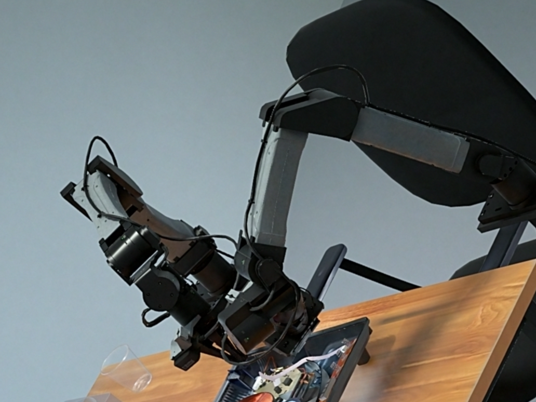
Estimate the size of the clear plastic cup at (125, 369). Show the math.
Physical span ~ 9.4 cm
Edge pixels: (109, 353), (144, 388)
Span in the image = sqrt((144 - 109)**2 + (388 - 353)**2) = 49 px
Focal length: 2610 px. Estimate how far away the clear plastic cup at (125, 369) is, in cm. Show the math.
Distance from the camera = focal length * physical span / span in the image = 2610 * 9.4 / 49 = 500.7 cm
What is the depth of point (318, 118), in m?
3.915
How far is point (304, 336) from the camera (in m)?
4.079
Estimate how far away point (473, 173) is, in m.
4.044
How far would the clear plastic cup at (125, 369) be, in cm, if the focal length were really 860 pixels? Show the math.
Distance from the camera = focal length * physical span / span in the image = 860 * 9.4 / 49 = 165.0 cm
